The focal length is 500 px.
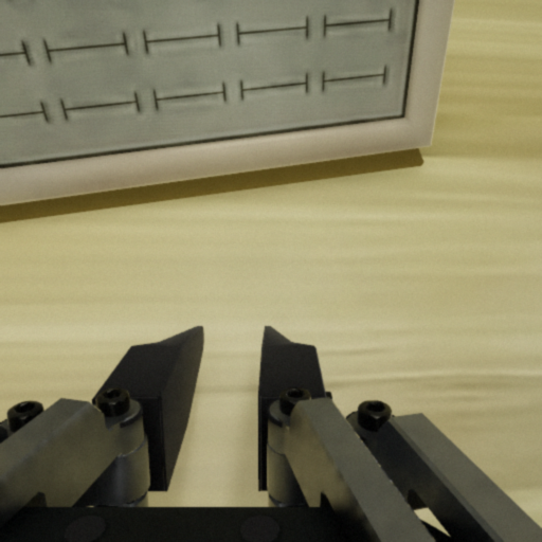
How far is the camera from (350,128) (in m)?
0.196

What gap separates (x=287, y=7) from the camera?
0.552 feet

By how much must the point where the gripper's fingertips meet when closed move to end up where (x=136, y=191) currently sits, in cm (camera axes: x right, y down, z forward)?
(-4.2, -5.0, 4.5)

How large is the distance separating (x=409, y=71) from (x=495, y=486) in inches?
6.76

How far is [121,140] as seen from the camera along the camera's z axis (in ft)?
0.593

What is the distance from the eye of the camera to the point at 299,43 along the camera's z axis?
17.6 centimetres

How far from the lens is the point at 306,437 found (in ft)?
0.226

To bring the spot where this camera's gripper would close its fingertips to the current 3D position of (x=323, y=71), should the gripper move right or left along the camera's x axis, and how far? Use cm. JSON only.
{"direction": "right", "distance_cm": 3.1}

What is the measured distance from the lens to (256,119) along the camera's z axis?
0.188 m

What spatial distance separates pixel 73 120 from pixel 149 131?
2.6 centimetres

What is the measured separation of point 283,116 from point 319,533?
0.160 meters

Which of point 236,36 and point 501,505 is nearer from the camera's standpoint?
point 501,505

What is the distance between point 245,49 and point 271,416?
0.444ft

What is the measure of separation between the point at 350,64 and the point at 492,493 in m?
0.165

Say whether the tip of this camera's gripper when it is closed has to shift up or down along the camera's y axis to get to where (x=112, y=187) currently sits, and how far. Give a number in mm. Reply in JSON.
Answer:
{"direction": "up", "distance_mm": 49}

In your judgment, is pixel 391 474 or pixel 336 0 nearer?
pixel 391 474

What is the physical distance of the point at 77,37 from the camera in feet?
0.521

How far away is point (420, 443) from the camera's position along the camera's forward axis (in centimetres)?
6.3

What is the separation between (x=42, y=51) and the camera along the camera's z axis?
15.9 cm

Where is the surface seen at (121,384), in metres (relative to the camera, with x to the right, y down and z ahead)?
(-0.029, 0.022, 0.096)

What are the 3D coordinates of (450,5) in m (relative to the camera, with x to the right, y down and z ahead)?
(0.064, -0.094, 0.177)

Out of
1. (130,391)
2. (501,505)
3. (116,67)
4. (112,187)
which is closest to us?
(501,505)

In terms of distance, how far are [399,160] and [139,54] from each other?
0.115m

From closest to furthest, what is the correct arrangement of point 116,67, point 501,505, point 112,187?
point 501,505 → point 116,67 → point 112,187

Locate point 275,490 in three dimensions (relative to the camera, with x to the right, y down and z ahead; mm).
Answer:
(1, 38, 86)

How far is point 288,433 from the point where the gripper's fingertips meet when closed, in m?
0.075

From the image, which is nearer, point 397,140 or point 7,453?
point 7,453
